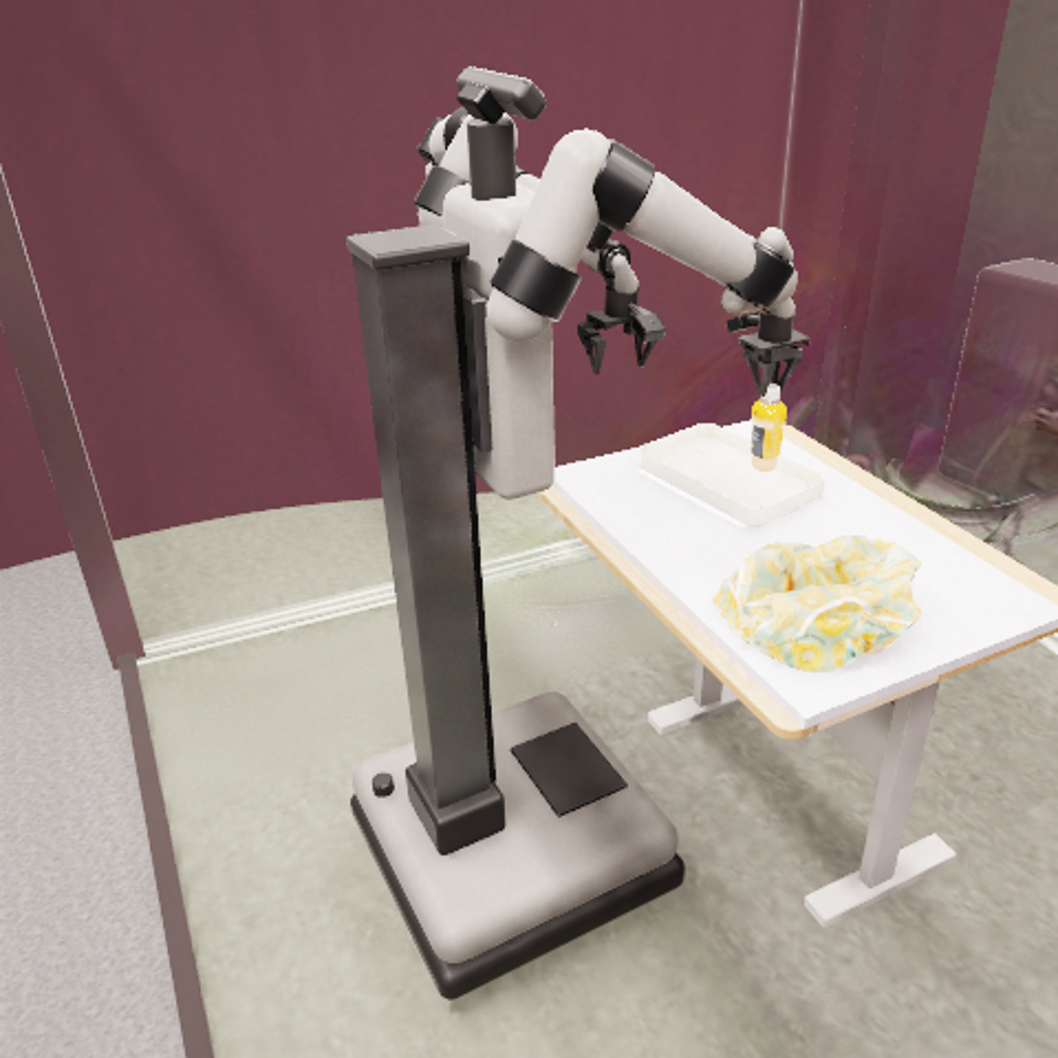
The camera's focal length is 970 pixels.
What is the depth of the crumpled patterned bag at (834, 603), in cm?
139.3
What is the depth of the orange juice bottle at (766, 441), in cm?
178.8
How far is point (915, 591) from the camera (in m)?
1.53
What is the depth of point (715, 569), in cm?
158.4
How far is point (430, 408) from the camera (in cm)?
130.2
